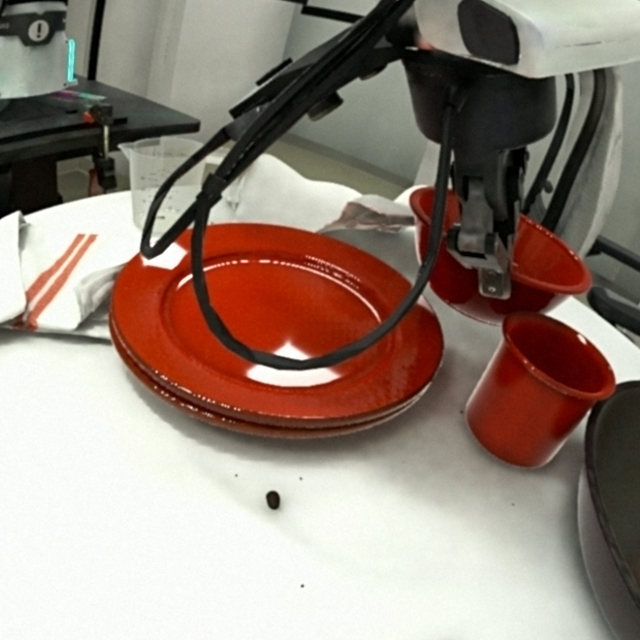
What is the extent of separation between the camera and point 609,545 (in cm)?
18.6

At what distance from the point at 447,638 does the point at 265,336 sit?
0.235 m

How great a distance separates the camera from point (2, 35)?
1.757 feet

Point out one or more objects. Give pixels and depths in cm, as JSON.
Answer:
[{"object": "office chair", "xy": [577, 178], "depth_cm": 73.7}, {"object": "white towel", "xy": [32, 272], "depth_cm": 34.0}, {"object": "red mug", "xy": [523, 372], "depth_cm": 27.2}]

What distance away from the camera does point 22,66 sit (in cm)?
57.2

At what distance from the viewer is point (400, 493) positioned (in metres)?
0.267

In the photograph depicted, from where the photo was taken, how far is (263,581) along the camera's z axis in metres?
0.205

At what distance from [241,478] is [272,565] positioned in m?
0.057

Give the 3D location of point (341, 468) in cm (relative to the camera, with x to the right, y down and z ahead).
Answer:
(1.3, 9.1, 27.5)

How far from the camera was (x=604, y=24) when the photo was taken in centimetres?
11.1

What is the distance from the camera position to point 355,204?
0.457m

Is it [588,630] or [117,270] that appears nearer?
[588,630]

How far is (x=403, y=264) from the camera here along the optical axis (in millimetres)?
530

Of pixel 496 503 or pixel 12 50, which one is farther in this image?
pixel 12 50

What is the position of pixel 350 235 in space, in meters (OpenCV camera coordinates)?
(0.036, -0.104, 0.564)

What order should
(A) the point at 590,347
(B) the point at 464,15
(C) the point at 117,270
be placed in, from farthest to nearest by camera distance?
(C) the point at 117,270, (A) the point at 590,347, (B) the point at 464,15

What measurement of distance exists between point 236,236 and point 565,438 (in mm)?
333

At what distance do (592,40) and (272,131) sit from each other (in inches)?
4.29
